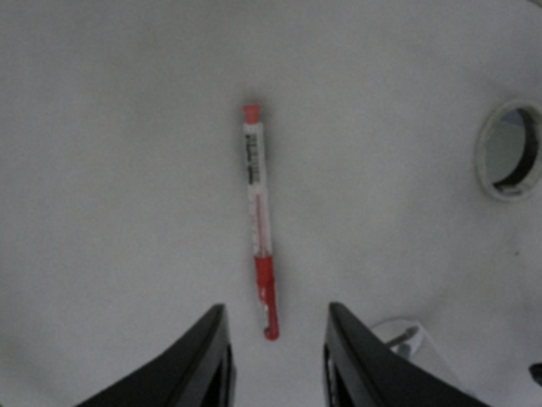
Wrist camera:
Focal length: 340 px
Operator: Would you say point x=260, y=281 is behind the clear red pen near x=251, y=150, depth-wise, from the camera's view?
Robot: Yes.
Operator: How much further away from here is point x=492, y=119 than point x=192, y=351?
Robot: 9.6 centimeters.
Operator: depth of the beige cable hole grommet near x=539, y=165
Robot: 17.4 centimeters.
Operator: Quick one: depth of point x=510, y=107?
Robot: 15.7 centimeters.
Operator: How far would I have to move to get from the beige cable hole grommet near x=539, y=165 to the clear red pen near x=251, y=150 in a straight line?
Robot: 19.1 centimeters.
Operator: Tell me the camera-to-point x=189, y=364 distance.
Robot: 5.9 centimeters.
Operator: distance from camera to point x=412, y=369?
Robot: 5.3 centimeters.
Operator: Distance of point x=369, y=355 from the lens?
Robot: 6.1 centimeters.
